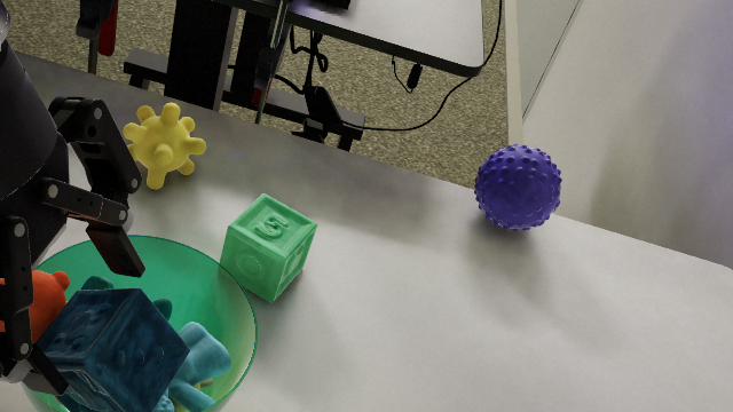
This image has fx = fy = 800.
As the crow flies, the purple ball at pixel (x=512, y=200) to the yellow toy at pixel (x=158, y=156) is thirty-three centimetres.
The estimated distance from the surface at (x=648, y=323) to the green cube at pixel (x=265, y=269) is thirty-eight centimetres.
Of the pair the surface at (x=674, y=176) and the green cube at pixel (x=265, y=269), the one farther out is the surface at (x=674, y=176).
Between the surface at (x=7, y=52) and the surface at (x=202, y=157), the one lying at greater depth is the surface at (x=202, y=157).
